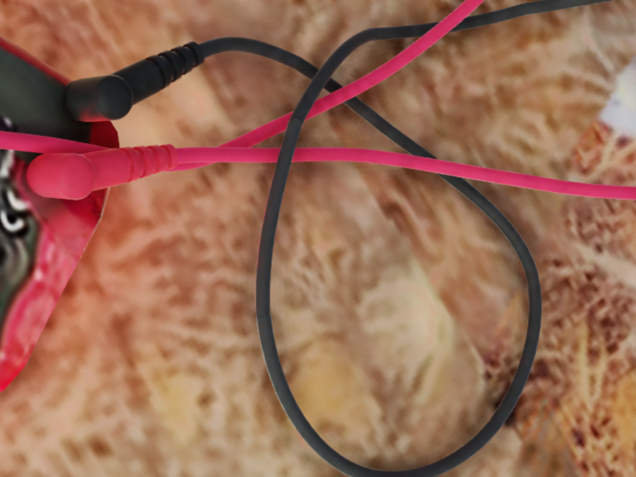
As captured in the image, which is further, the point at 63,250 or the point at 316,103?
the point at 316,103

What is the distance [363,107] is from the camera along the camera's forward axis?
0.747ft

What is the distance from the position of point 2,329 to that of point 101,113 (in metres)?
0.051

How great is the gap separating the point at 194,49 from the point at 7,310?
0.072 metres

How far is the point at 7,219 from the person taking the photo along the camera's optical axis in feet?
0.546

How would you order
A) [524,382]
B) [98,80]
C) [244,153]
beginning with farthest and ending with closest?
1. [524,382]
2. [244,153]
3. [98,80]

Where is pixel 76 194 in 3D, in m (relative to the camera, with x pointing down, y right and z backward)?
(-0.009, -0.050, -0.161)

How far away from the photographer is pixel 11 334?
0.170m

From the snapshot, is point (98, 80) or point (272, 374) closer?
point (98, 80)

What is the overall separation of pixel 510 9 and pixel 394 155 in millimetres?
63

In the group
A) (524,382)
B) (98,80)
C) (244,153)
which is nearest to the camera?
(98,80)

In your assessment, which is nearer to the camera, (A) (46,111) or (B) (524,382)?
(A) (46,111)

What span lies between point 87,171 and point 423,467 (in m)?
0.119

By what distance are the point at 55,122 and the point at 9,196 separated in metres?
0.020

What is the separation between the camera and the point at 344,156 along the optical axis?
0.213m

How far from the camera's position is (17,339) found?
0.172 metres

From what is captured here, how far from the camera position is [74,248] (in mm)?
179

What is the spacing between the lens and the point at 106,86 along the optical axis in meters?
0.164

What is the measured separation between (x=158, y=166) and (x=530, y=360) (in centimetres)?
12.3

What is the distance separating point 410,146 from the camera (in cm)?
23.5

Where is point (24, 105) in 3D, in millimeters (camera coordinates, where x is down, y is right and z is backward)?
(-29, -63, -168)

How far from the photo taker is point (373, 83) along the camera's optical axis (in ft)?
0.726

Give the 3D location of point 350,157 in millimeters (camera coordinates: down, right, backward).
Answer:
(-22, 9, -214)
